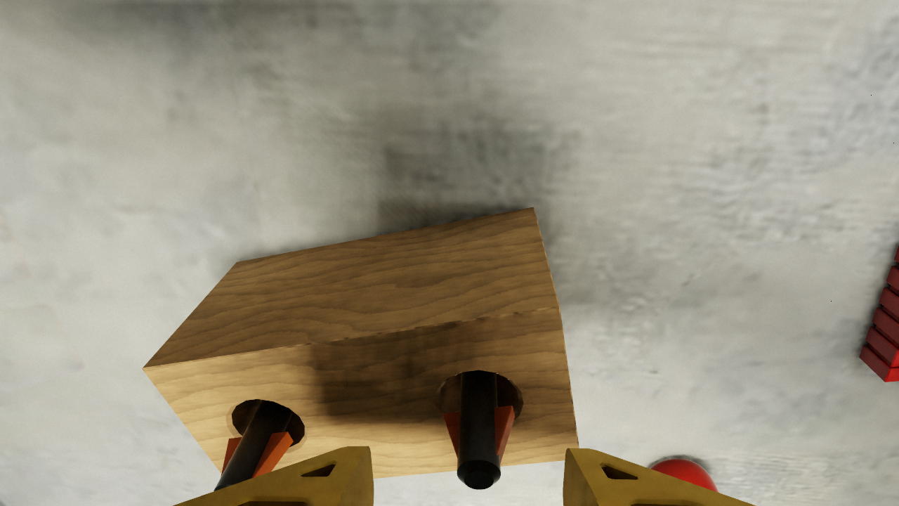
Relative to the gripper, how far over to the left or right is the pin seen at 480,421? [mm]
right by 3 mm
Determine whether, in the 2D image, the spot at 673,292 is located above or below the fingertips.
above
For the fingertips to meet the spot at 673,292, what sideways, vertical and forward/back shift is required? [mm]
right by 68 mm / up by 5 mm / forward by 70 mm
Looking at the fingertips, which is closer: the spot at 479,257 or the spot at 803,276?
the spot at 479,257
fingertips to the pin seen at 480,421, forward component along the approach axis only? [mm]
12 mm
